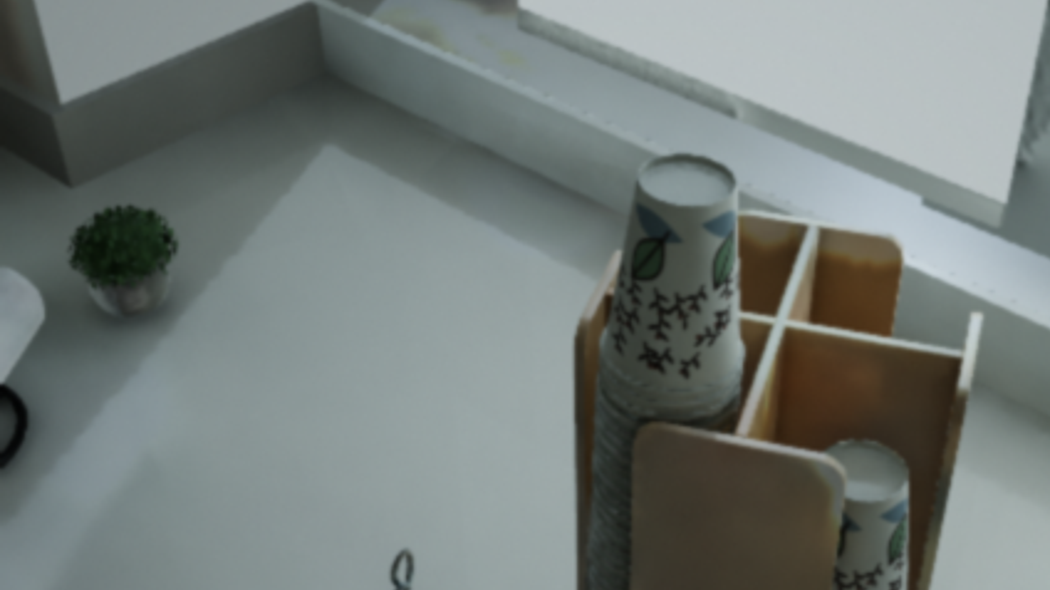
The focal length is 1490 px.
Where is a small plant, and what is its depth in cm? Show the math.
Position in the image: (127, 256)
Edges: (97, 210), (160, 303)
Size in pixels = sqrt((160 - 97)^2 + (303 - 210)^2) = 112 px
Real size: about 12.1 cm
Distance from the camera = focal length * real size / size in pixels = 1490 * 12.1 / 112 = 161.0 cm
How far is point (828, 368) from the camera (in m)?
0.93
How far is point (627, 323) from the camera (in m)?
0.84
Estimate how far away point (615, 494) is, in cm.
91.3
